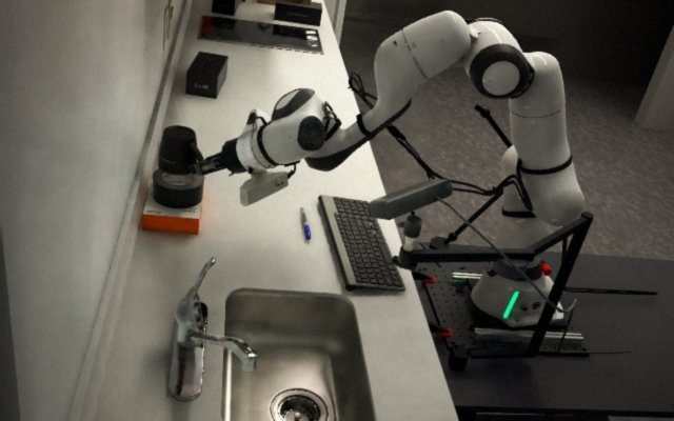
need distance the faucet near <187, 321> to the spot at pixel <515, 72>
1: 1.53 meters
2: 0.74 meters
2
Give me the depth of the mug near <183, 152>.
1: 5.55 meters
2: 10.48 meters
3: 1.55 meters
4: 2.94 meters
3
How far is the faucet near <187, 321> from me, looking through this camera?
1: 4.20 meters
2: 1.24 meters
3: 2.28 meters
2
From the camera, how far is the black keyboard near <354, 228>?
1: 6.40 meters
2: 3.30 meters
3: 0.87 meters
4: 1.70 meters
4
